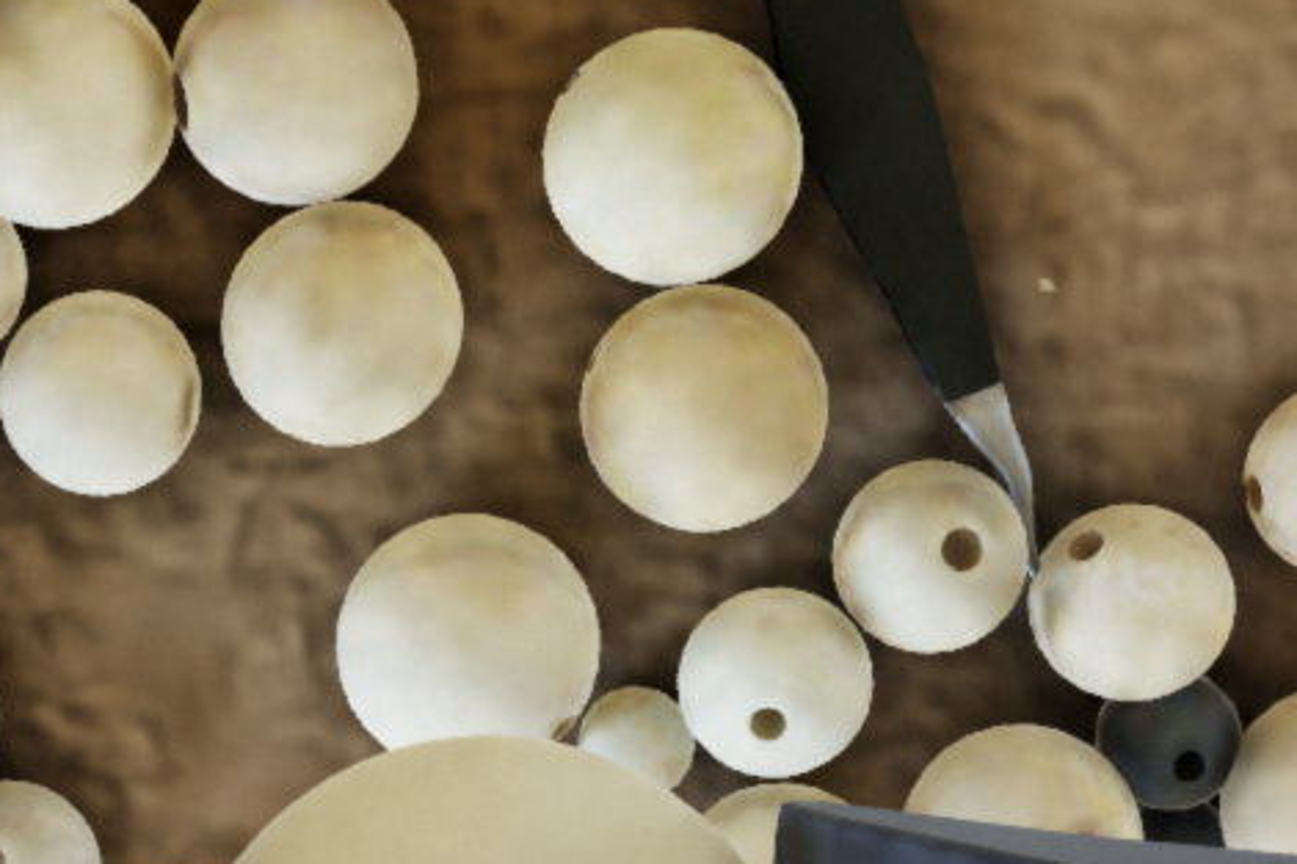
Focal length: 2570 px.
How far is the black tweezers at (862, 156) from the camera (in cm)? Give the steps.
Actual size ≈ 1.3 cm
Opposite edges: (817, 173), (943, 127)
Size in pixels = √((943 − 817)² + (173 − 127)²) = 134 px
Distance from the camera = focal length × actual size ÷ size in pixels = 2570 × 1.3 ÷ 134 = 24.9 cm
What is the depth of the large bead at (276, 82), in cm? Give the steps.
Actual size ≈ 2.4 cm
Opposite edges: (171, 82), (416, 82)
Size in pixels = 416 − 171 = 245 px
Distance from the camera = focal length × actual size ÷ size in pixels = 2570 × 2.4 ÷ 245 = 25.2 cm
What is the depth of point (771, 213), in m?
0.242
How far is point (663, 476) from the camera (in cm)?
24.6
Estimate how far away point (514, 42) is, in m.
0.258
